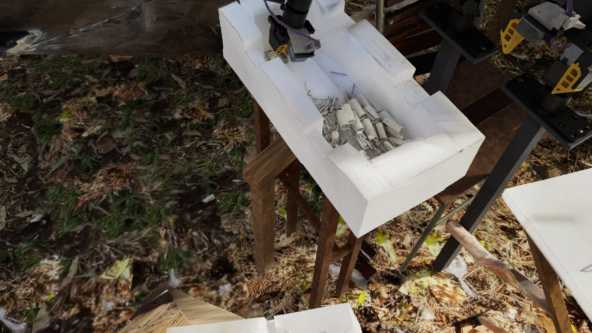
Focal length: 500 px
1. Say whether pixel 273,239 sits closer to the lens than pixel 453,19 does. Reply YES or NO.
NO
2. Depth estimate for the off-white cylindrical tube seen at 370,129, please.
Approximately 117.0 cm.
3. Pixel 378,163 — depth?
About 99.2 cm from the camera.
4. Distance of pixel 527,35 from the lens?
Looks like 69.6 cm.
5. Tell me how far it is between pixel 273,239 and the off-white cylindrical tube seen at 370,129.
They're about 78.4 cm apart.
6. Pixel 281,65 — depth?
The depth is 113.3 cm.
